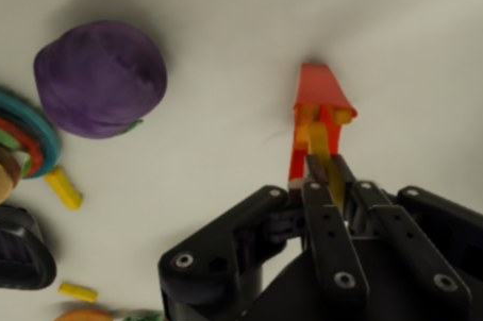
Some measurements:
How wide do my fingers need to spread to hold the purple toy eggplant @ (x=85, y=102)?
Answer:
7.3 centimetres
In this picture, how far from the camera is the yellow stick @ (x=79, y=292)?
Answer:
42.6 centimetres
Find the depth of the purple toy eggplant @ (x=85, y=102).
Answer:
16.3 centimetres
